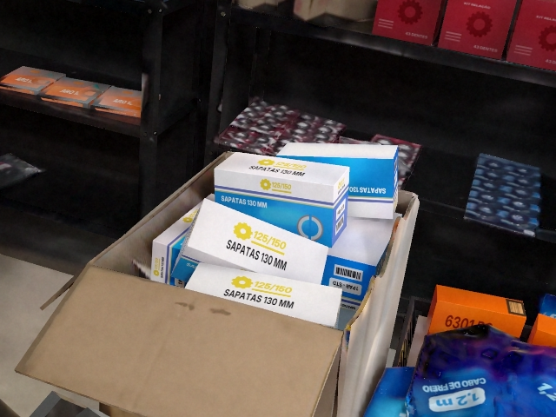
How far does the surface at (136, 49) lie from the point of view of this shot? Give it in m. Reply in plain English.
1.90 m or so.
Work out how far the blue bag seen at (449, 360) is from the surface at (341, 399). Give it in m. Reply in plain English.
approx 0.23 m
What's the distance between the white blue box seen at (225, 229) and the orange flat box seen at (20, 82)? Give it in m. Reply in plain English.
Looks like 1.34 m.
how far is it the surface at (340, 320) to the surface at (67, 73)
Give it in m. Reply in plain English.
About 1.47 m apart.
Now determine: the surface at (340, 320) or the surface at (17, 193), which is farther from the camera? Reply in plain English.
The surface at (17, 193) is the more distant one.
